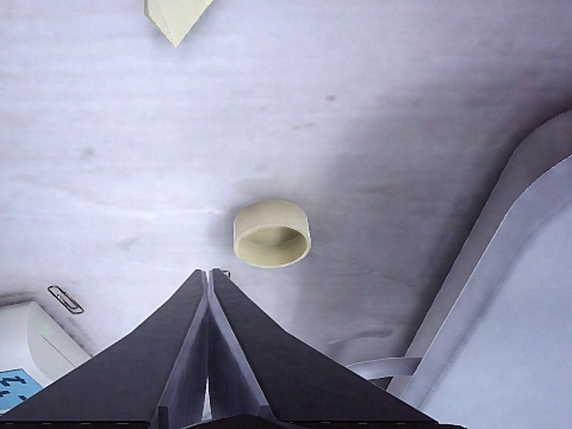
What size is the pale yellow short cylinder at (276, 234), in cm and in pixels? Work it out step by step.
Actual size ≈ 2.9 cm
Opposite edges: (233, 234), (309, 234)
Apparent size = 309 - 233 = 76 px
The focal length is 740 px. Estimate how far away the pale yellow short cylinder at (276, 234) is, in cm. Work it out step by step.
Distance from the camera = focal length × actual size / apparent size = 740 × 2.9 / 76 = 28.2 cm
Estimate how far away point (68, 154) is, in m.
0.27
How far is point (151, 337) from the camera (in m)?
0.13
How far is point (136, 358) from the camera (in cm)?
11.9
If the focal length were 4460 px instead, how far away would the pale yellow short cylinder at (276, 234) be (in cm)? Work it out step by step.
Distance from the camera = focal length × actual size / apparent size = 4460 × 2.9 / 76 = 170.2 cm
